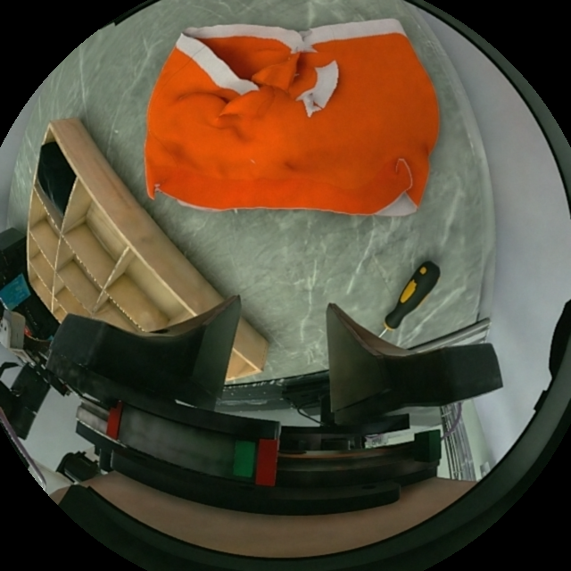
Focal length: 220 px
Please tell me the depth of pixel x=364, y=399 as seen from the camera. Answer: 6.8 centimetres
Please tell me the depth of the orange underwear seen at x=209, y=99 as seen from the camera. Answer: 12.3 centimetres
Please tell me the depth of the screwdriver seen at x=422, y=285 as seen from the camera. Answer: 20.0 centimetres
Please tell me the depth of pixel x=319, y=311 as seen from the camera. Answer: 27.1 centimetres
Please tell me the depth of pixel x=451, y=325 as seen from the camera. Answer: 26.2 centimetres
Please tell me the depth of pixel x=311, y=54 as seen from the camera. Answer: 9.9 centimetres
